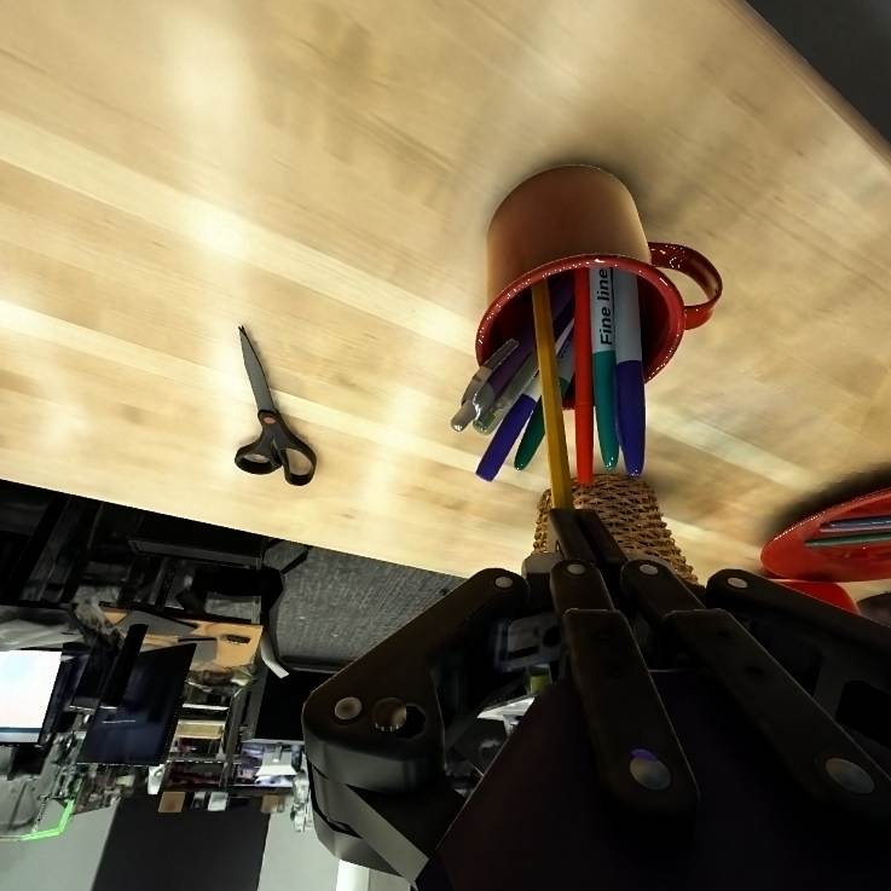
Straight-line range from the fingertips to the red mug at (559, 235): 0.124 m.
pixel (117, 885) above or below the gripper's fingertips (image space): Below.
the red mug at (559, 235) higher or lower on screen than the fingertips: Higher.
